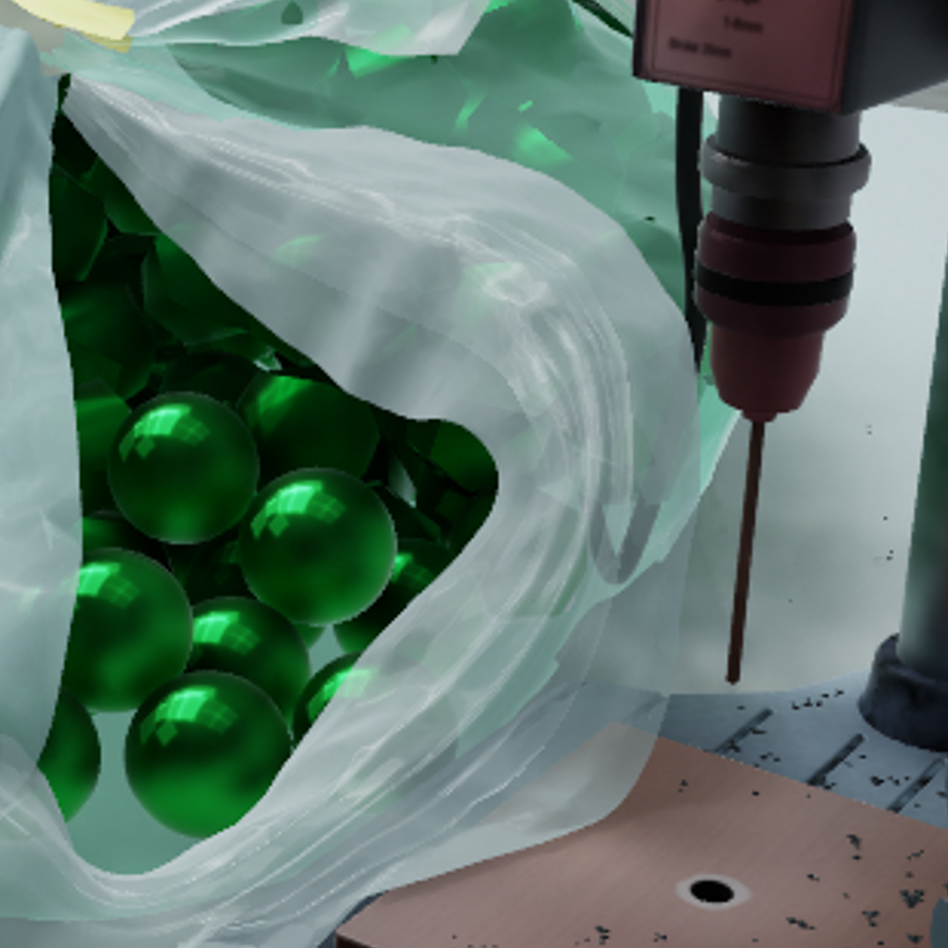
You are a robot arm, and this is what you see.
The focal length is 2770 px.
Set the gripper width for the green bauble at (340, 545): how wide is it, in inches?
Roughly 1.5 in.
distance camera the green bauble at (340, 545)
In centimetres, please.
Roughly 65.4 cm.
